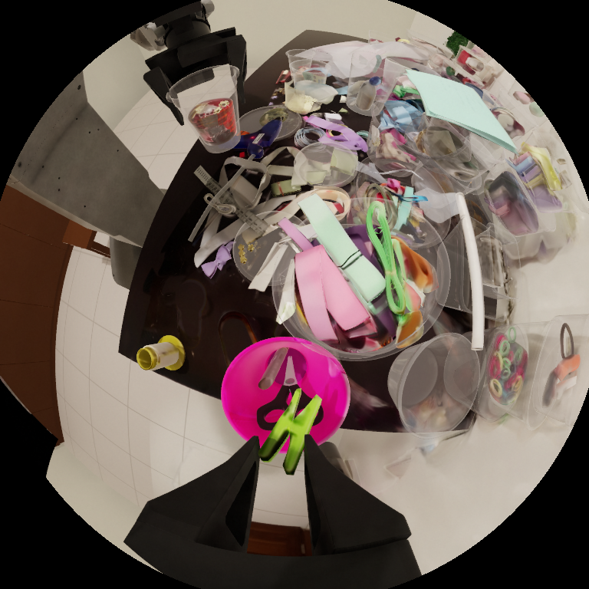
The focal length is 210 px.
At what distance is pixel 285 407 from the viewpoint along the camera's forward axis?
0.175 m

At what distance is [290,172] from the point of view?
330 millimetres

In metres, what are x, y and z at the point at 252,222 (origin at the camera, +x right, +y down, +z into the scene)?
(-0.063, -0.109, 0.306)

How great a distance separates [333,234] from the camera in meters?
0.190

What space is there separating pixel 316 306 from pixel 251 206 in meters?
0.219

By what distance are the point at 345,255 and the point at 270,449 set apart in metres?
0.161

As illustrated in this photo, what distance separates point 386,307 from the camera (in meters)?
0.171

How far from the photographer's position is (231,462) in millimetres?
65

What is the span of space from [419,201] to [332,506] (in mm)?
366

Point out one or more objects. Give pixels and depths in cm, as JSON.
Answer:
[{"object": "clear tub", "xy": [435, 399], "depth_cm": 26.5}, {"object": "light blue ribbon coil", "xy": [315, 129], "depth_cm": 33.8}, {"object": "lilac small bow", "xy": [225, 255], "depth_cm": 30.3}, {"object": "mint paper", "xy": [440, 108], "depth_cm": 15.1}, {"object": "mint ribbon hank", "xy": [314, 207], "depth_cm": 19.8}]

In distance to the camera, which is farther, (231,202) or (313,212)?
(231,202)

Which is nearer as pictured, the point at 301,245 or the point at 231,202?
the point at 301,245

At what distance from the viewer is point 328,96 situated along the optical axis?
1.069 ft

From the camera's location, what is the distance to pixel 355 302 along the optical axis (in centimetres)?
16.2

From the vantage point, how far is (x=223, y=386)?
0.145 metres

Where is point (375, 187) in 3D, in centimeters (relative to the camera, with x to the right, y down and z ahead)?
(12.4, -16.4, 28.2)

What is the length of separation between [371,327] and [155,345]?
0.893ft

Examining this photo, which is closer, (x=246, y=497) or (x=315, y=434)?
(x=246, y=497)
